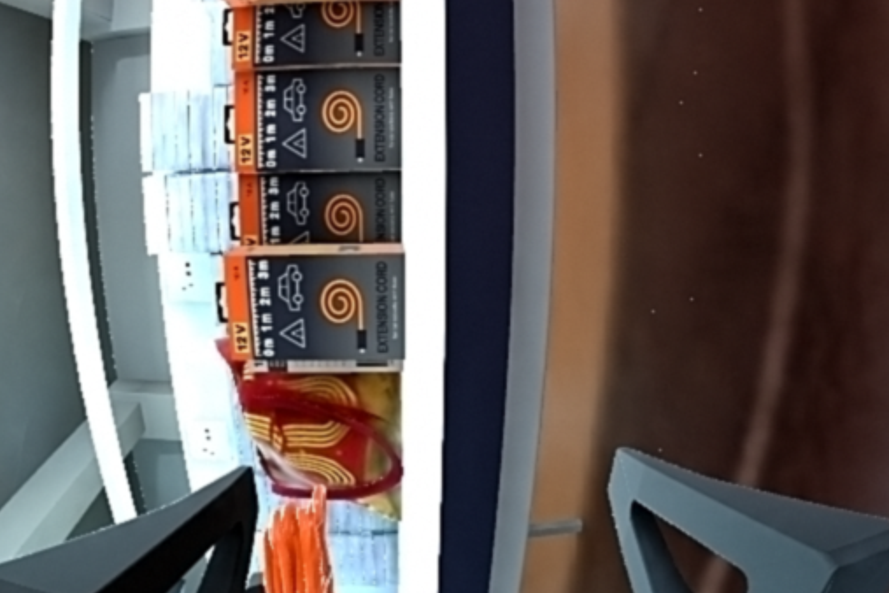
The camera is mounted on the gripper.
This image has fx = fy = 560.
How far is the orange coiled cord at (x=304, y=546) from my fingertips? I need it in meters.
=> 0.259 meters
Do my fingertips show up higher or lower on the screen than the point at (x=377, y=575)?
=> higher
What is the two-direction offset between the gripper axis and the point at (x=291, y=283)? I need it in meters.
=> left: 0.110 meters and down: 0.075 meters
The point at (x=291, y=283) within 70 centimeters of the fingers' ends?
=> yes
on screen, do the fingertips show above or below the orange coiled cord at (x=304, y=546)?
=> above
